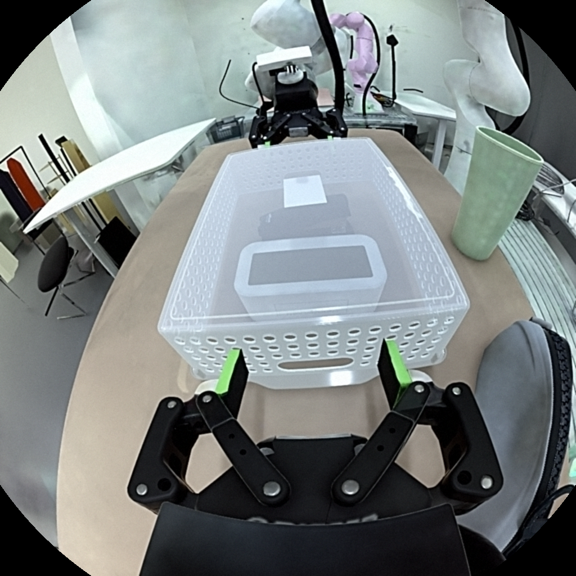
Q1. Please compare the spot at pixel (127, 152) and the white basket located at (321, 237) and say which is nearer to the camera.
A1. The white basket located at (321, 237), by the look of it.

Q2. Is the spot at pixel (555, 307) farther from the camera than the light green cup located at (508, 160)?
A2. yes

Q3. Of the spot at pixel (466, 442) and the spot at pixel (297, 59), which one is farther from the camera?
A3. The spot at pixel (297, 59).

Q4. Can you tell how far the spot at pixel (126, 476) is from the camera in inches?
A4. 5.8 in, roughly.

